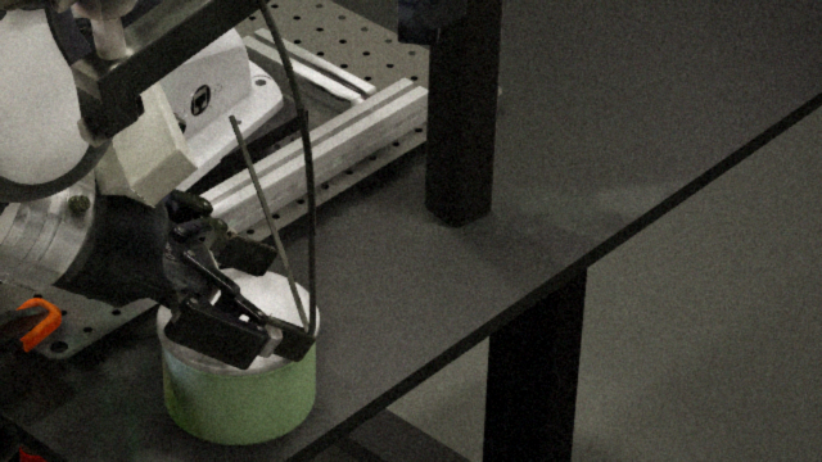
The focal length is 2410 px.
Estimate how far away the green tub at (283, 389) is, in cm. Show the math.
Real size ~ 9.8 cm
Opposite edges: (164, 395), (315, 392)
Size in pixels = sqrt((315 - 164)**2 + (395 - 392)**2) = 151 px
Distance from the camera = focal length * real size / size in pixels = 2410 * 9.8 / 151 = 156.4 cm
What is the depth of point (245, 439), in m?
1.541
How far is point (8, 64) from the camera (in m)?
1.255
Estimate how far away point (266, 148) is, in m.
1.753
